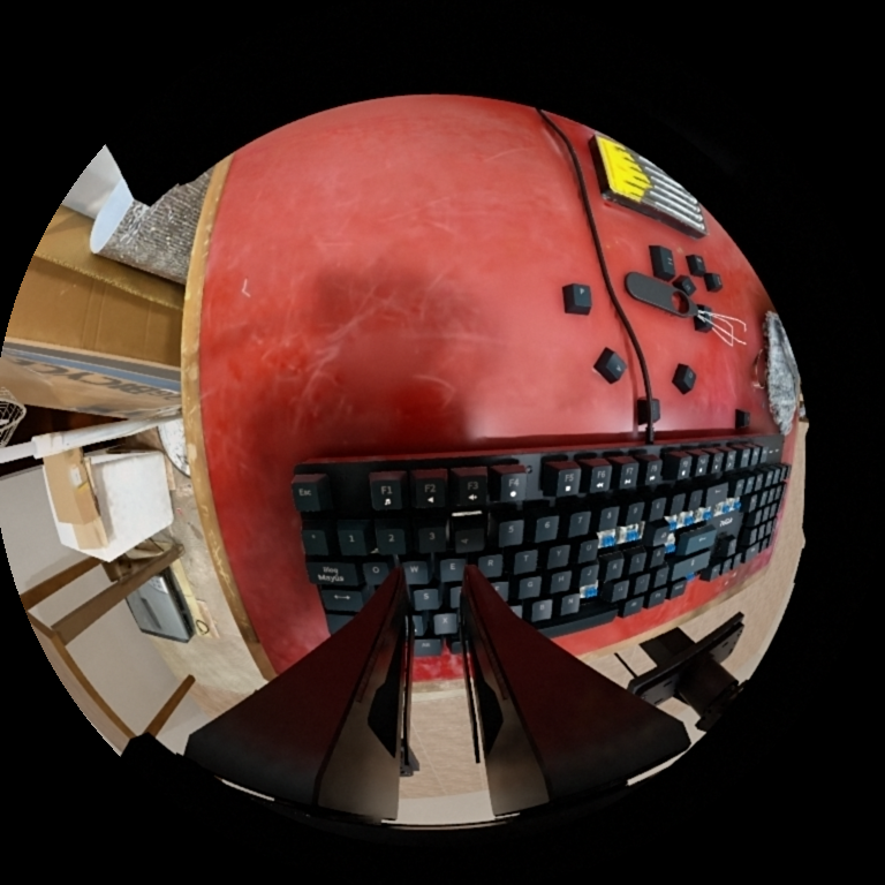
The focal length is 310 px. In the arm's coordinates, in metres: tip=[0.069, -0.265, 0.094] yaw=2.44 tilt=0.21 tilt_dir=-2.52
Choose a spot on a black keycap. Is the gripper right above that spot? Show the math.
Black keycap: pixel (570, 294)
Spot straight below the gripper: (426, 518)
Offset right in the picture: about 0.093 m
Offset up in the picture: about 0.121 m
Picture right, in the arm's axes = (cos(yaw), sin(yaw)) = (cos(2.44), sin(2.44)) = (-0.764, 0.645)
Picture up, in the arm's axes = (-sin(yaw), cos(yaw)) = (-0.645, -0.764)
Move = offset right * picture right + offset up * picture up = 0.093 * (-0.764, 0.645) + 0.121 * (-0.645, -0.764) = (-0.149, -0.032) m
New position = tip + move = (0.069, -0.265) + (-0.149, -0.032) = (-0.080, -0.297) m
Length of the move = sqrt((-0.149)^2 + (-0.032)^2) = 0.152 m
Lined up (within 0.02 m)? 0.152 >= 0.02, so no
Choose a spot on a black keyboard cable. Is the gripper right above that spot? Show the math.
Black keyboard cable: pixel (650, 425)
Spot straight below the gripper: (426, 518)
Offset right in the picture: about 0.146 m
Offset up in the picture: about 0.040 m
Picture right, in the arm's axes = (cos(yaw), sin(yaw)) = (cos(2.44), sin(2.44)) = (-0.764, 0.645)
Picture up, in the arm's axes = (-sin(yaw), cos(yaw)) = (-0.645, -0.764)
Move = offset right * picture right + offset up * picture up = 0.146 * (-0.764, 0.645) + 0.040 * (-0.645, -0.764) = (-0.137, 0.064) m
New position = tip + move = (0.069, -0.265) + (-0.137, 0.064) = (-0.068, -0.201) m
Length of the move = sqrt((-0.137)^2 + 0.064^2) = 0.151 m
Lined up (within 0.02 m)? 0.151 >= 0.02, so no
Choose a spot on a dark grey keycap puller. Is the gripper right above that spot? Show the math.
Dark grey keycap puller: pixel (663, 294)
Spot straight below the gripper: (426, 518)
Offset right in the picture: about 0.175 m
Offset up in the picture: about 0.135 m
Picture right, in the arm's axes = (cos(yaw), sin(yaw)) = (cos(2.44), sin(2.44)) = (-0.764, 0.645)
Picture up, in the arm's axes = (-sin(yaw), cos(yaw)) = (-0.645, -0.764)
Move = offset right * picture right + offset up * picture up = 0.175 * (-0.764, 0.645) + 0.135 * (-0.645, -0.764) = (-0.221, 0.010) m
New position = tip + move = (0.069, -0.265) + (-0.221, 0.010) = (-0.152, -0.255) m
Length of the move = sqrt((-0.221)^2 + 0.010^2) = 0.221 m
Lined up (within 0.02 m)? 0.221 >= 0.02, so no
